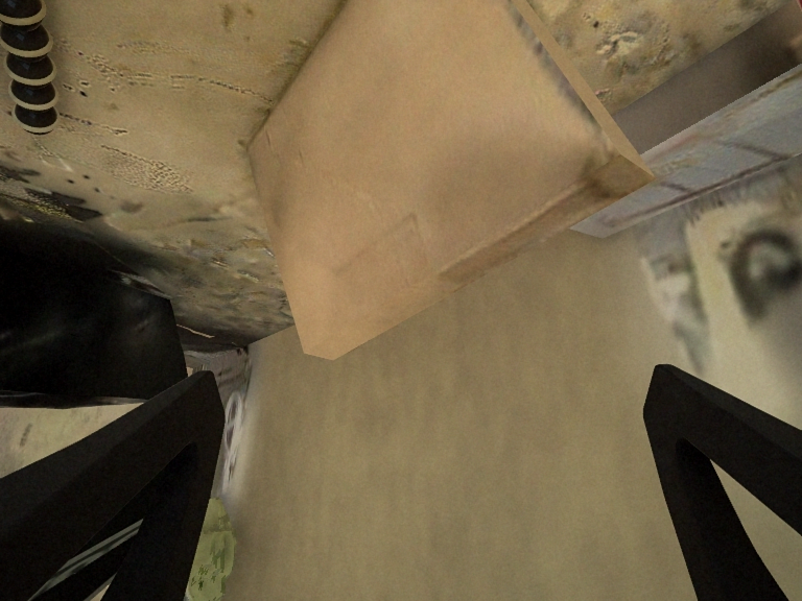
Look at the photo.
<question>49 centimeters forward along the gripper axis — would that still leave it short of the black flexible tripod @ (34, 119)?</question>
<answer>Nope.</answer>
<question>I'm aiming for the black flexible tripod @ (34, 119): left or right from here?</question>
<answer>Looks like left.</answer>
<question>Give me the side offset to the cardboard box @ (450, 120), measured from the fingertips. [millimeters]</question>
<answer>I'd say 13 millimeters right.</answer>
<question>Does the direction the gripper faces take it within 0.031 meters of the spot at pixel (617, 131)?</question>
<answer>Nope.</answer>
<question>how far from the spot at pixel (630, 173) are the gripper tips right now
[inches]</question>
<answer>My estimate: 5.2 inches.</answer>
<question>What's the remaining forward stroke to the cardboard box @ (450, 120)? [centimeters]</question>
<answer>17.7 centimeters.</answer>
